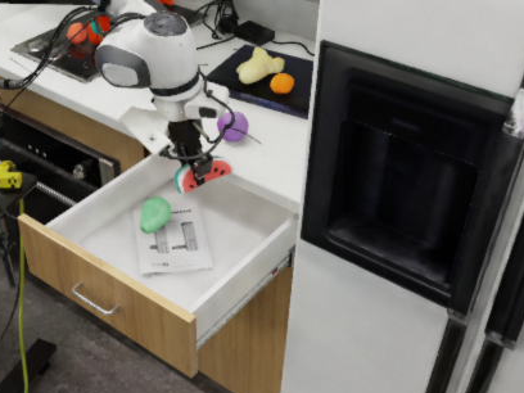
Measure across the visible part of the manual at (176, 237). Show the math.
Physical size ~ 14.9 cm
Opposite edges: (137, 243), (205, 234)
Apparent size = sqrt((205 - 137)**2 + (243 - 234)**2) = 69 px
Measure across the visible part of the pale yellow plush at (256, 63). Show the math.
Physical size ~ 9.2 cm
Opposite edges: (236, 72), (272, 58)
Apparent size = sqrt((272 - 236)**2 + (72 - 58)**2) = 39 px
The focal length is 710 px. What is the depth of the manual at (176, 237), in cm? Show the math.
Distance from the camera = focal length * physical size / apparent size = 710 * 14.9 / 69 = 153.3 cm
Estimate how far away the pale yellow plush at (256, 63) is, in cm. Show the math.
Distance from the camera = focal length * physical size / apparent size = 710 * 9.2 / 39 = 167.5 cm
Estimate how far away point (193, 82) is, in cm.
121.5
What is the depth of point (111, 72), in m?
1.219
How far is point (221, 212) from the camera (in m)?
1.624
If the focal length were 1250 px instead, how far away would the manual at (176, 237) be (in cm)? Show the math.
Distance from the camera = focal length * physical size / apparent size = 1250 * 14.9 / 69 = 269.9 cm
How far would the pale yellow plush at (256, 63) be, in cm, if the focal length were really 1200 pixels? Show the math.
Distance from the camera = focal length * physical size / apparent size = 1200 * 9.2 / 39 = 283.1 cm
